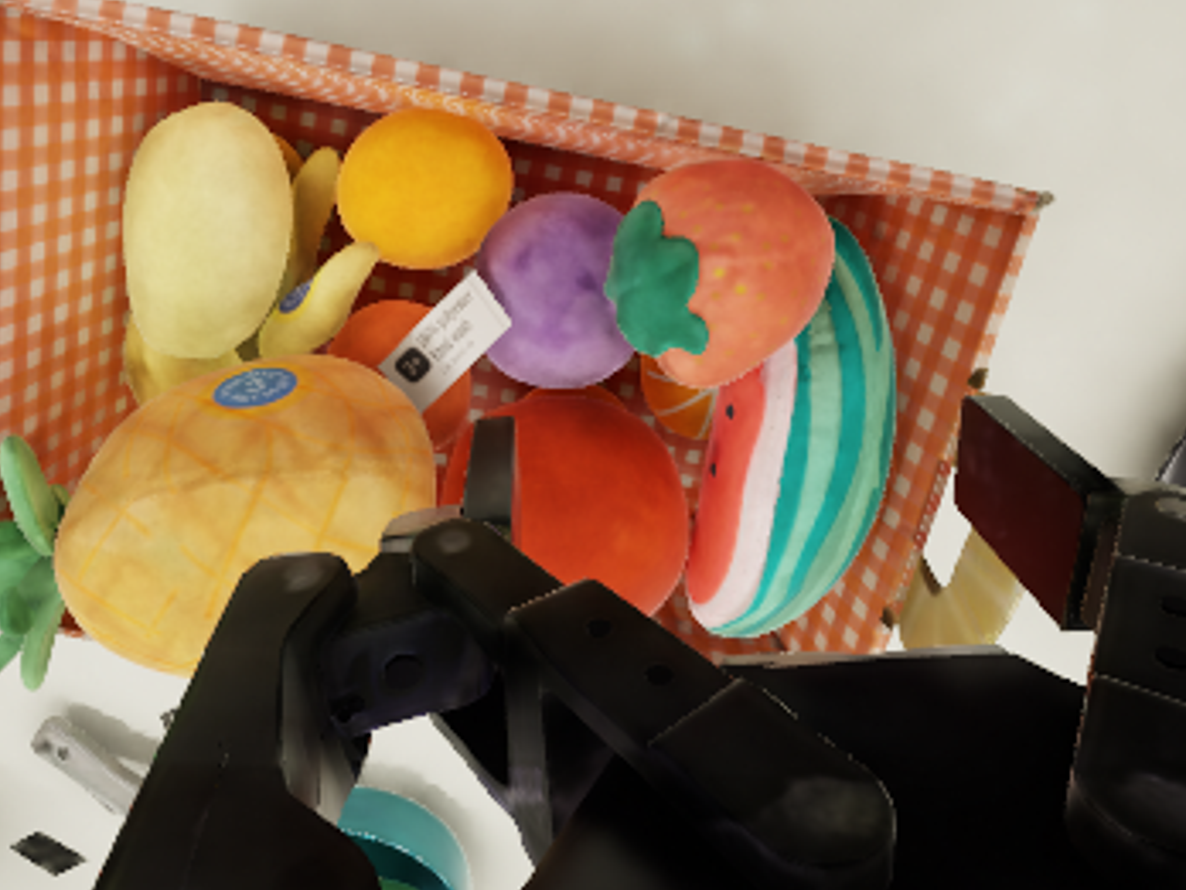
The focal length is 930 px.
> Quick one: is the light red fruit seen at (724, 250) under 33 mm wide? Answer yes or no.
no
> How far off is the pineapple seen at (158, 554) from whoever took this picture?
About 220 mm.
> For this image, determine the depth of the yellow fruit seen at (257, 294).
About 274 mm.
